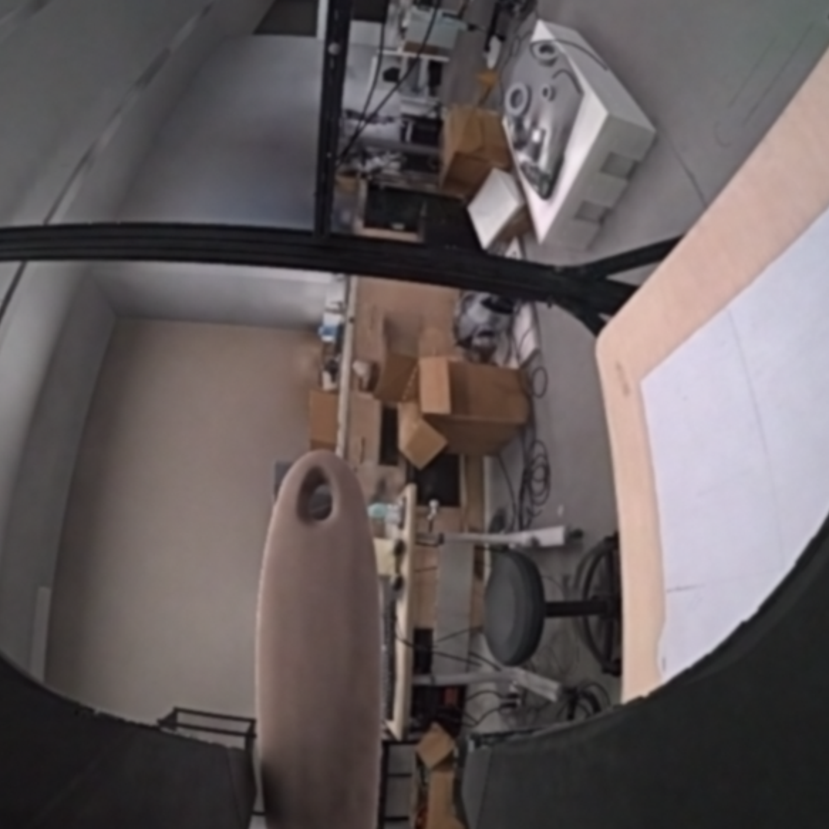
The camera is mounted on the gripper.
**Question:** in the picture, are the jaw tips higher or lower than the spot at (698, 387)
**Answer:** Lower

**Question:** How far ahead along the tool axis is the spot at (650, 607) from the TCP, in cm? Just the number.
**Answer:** 29.8

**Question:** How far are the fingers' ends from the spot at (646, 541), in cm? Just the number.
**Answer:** 42.7

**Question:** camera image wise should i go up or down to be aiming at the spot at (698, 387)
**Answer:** up

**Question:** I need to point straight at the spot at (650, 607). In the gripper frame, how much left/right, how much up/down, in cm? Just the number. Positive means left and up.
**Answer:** (-26.8, -11.8)

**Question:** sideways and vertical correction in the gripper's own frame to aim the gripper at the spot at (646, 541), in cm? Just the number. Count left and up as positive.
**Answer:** (-27.1, -5.8)

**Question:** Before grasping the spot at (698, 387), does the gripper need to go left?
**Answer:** Nope

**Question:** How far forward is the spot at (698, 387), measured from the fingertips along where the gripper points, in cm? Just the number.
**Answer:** 24.8

